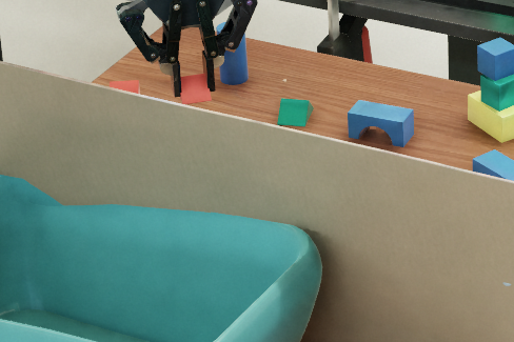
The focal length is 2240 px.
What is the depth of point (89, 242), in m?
2.187
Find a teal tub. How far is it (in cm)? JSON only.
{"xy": [52, 315], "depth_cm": 223.7}
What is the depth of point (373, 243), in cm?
202.2
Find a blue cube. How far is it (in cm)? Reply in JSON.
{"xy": [497, 56], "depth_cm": 222.8}
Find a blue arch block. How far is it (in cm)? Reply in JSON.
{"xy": [367, 112], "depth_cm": 224.9}
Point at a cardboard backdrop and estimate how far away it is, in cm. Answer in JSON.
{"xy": [421, 277], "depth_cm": 202.7}
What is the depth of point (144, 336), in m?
2.189
